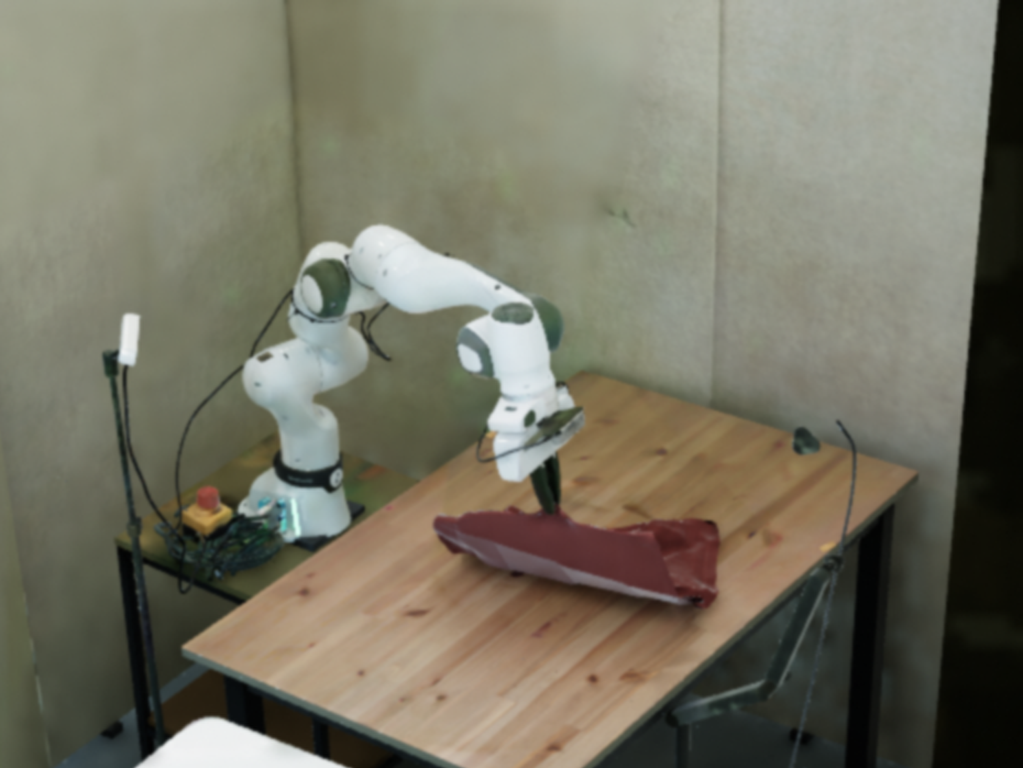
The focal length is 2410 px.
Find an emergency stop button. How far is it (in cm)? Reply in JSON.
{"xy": [213, 515], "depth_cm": 458.0}
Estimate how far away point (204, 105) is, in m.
4.75
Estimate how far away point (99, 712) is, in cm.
503.3
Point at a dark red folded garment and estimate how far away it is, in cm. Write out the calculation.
Pixel: (561, 541)
Edge pixels: (436, 534), (716, 565)
Apparent size = √((716 - 436)² + (565 - 534)²) = 282 px
Real size ≈ 48.6 cm
Depth = focal length · real size / apparent size = 2410 · 48.6 / 282 = 415.3 cm
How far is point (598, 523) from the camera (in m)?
4.29
